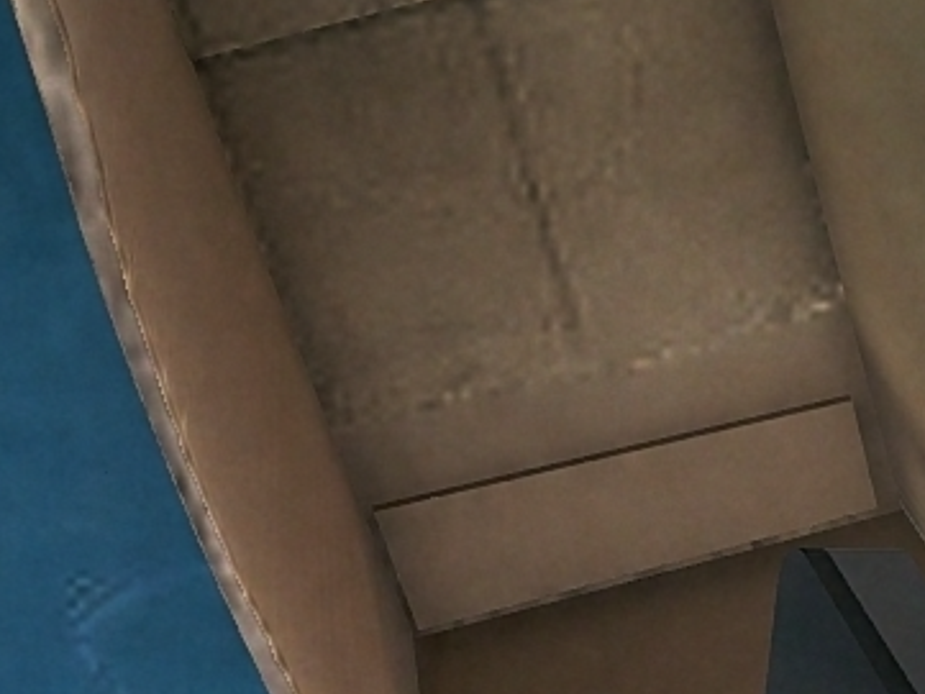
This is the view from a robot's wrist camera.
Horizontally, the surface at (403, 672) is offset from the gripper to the right.
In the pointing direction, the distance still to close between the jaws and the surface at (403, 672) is 248 millimetres.
